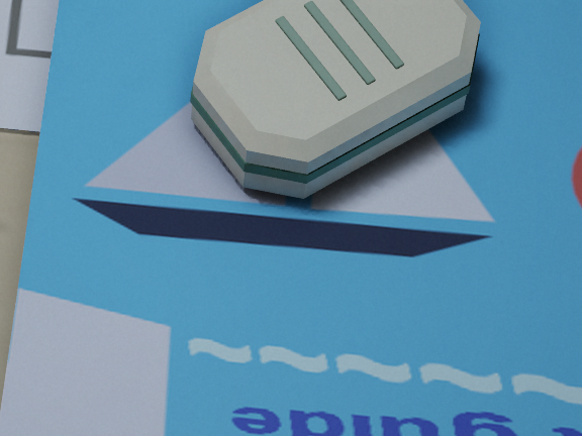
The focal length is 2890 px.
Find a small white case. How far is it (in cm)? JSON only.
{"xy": [298, 60], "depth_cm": 65.9}
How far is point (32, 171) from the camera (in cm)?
69.8
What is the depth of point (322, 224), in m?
0.66
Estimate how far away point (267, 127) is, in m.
0.65
